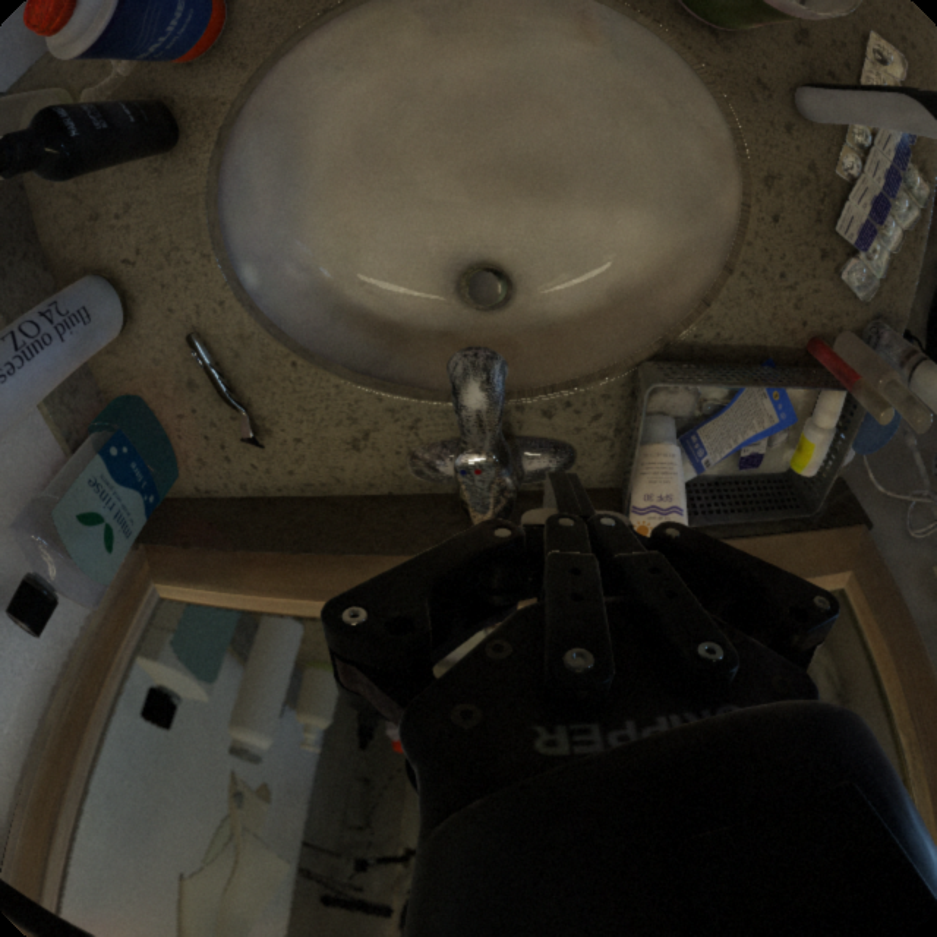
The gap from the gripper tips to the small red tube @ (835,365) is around 305 mm.
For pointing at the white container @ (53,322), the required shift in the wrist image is up.
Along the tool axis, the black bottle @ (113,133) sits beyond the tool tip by 66 mm.
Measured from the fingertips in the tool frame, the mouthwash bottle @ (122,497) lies 384 mm left, 85 mm down and 144 mm forward.
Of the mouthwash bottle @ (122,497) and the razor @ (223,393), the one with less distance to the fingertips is the razor.
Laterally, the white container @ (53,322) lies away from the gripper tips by 375 mm left.
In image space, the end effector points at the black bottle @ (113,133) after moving up.
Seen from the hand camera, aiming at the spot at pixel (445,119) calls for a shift up.
